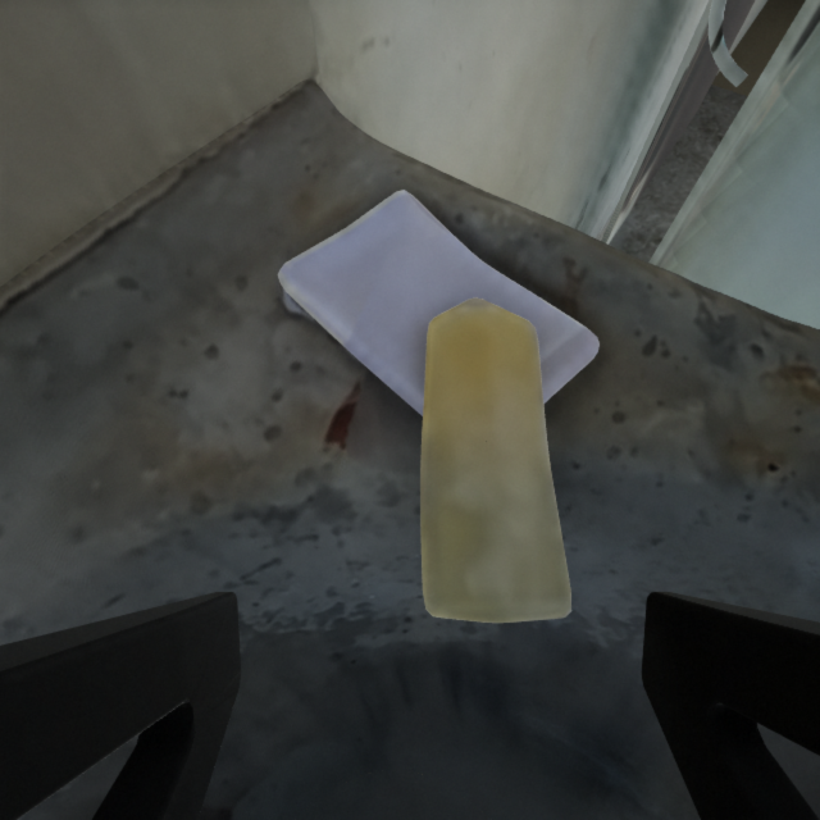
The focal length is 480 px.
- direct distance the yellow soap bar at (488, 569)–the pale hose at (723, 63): 46.0 inches
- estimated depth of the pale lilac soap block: 6.8 inches
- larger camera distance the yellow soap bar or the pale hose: the pale hose
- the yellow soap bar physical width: 1.4 inches
